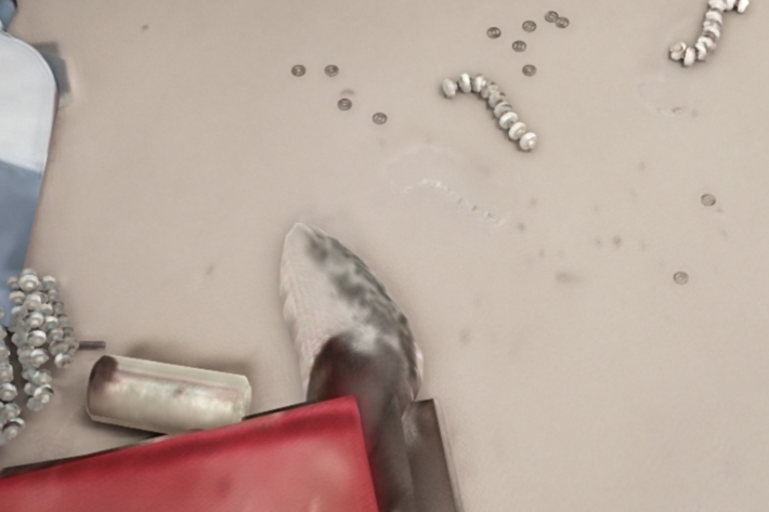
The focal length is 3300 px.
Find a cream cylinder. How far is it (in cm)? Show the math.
Location: (135, 396)
Edges: (86, 386), (248, 411)
Size in the image = √((248 − 86)² + (411 − 386)²) = 164 px
Physical size ≈ 12.6 cm
Distance from the camera = focal length × physical size / size in the image = 3300 × 12.6 / 164 = 253.5 cm
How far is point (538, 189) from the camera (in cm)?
271.0
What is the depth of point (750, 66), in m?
2.80
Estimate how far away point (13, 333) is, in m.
2.61
